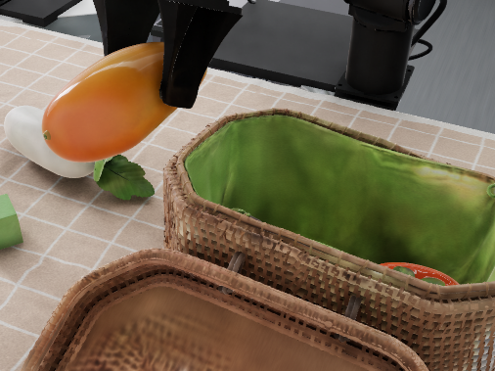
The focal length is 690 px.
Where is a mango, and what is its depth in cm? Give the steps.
Pixel: (109, 94)
Endpoints: (87, 67), (138, 143)
Span in the image = √((138 − 87)² + (143 − 67)²) = 92 px
Real span ≈ 5.9 cm
Depth = focal length × real span ÷ span in the image = 690 × 5.9 ÷ 92 = 44.3 cm
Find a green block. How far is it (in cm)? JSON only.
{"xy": [0, 216], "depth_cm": 59.8}
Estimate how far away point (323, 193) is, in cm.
58.1
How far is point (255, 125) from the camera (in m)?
0.566
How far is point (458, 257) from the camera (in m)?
0.547
